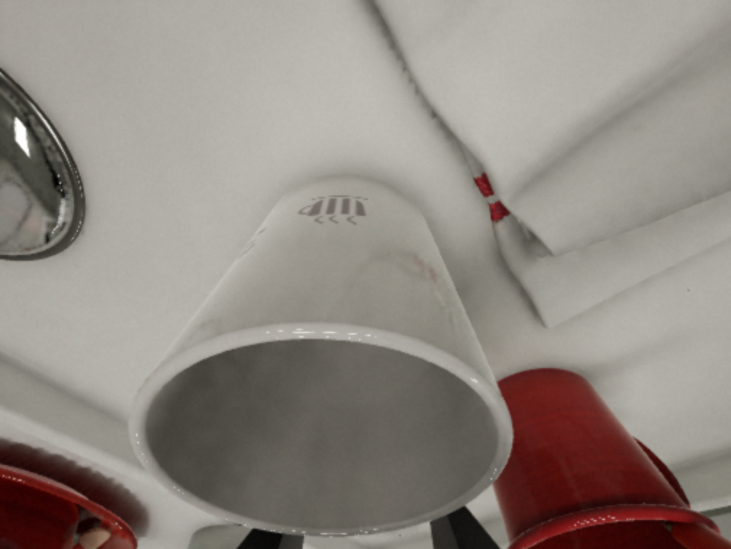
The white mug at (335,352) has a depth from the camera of 6 inches.
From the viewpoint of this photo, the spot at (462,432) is 3 inches away.
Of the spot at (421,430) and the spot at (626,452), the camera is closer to the spot at (421,430).
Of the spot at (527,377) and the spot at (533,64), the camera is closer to the spot at (533,64).
